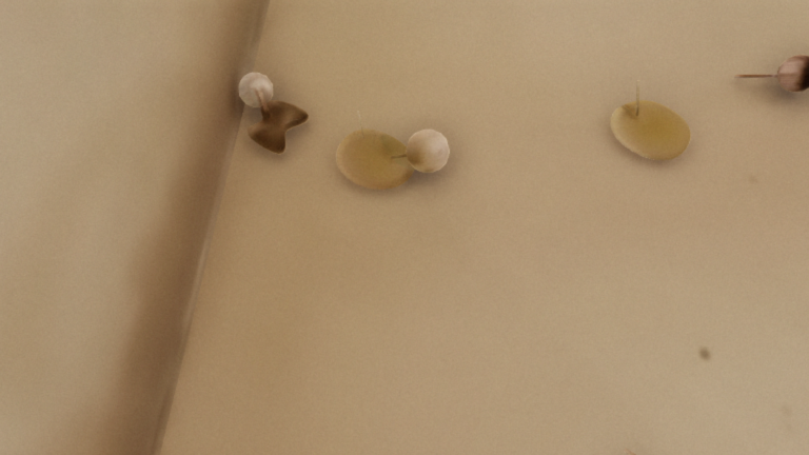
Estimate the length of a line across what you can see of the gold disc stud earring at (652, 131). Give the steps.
True size ≈ 1.7 cm
Edge pixels: (622, 105), (679, 154)
Size in the image = √((679 - 622)² + (154 - 105)²) = 75 px
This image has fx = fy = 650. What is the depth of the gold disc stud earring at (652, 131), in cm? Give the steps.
Depth = focal length × true size / size in the image = 650 × 1.7 / 75 = 14.7 cm
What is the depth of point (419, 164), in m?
0.14
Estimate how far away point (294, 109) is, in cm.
15.0
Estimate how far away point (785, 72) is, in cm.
14.8
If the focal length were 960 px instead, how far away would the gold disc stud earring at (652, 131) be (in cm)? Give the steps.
Depth = focal length × true size / size in the image = 960 × 1.7 / 75 = 21.8 cm
